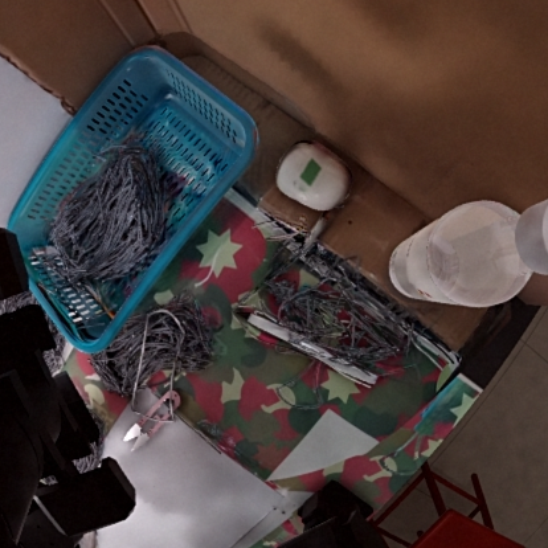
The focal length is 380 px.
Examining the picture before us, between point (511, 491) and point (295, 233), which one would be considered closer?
point (295, 233)

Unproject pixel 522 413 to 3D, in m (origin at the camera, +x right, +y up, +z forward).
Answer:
(0.800, -0.480, 1.011)

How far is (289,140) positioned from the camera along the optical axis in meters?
0.395

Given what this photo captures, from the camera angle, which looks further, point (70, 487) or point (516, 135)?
point (70, 487)

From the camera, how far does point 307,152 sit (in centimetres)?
35.9

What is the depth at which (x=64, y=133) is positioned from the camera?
0.368 meters

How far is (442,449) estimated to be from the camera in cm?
105.2

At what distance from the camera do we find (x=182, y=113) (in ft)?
1.358

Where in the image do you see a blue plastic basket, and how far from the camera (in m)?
(159,95), 0.419 m

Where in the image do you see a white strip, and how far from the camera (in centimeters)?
[283, 335], 39.3 centimeters

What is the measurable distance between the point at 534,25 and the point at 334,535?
350mm

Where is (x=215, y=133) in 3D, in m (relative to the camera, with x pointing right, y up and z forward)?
(-0.069, 0.156, 0.405)

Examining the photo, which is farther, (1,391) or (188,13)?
(188,13)

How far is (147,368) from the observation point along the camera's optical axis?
41.8cm

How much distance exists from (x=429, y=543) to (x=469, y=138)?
83.1cm

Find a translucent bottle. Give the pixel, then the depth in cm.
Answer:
(470, 254), 16.6 cm

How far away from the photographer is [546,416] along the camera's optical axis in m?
0.995

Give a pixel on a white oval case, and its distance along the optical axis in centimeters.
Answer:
(299, 170), 36.1 centimeters

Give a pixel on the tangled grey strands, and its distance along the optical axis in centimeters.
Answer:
(384, 350), 37.3 centimeters

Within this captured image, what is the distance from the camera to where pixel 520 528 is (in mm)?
984

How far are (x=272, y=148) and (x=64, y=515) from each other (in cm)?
38.0

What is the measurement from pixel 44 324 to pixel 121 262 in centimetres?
22.1
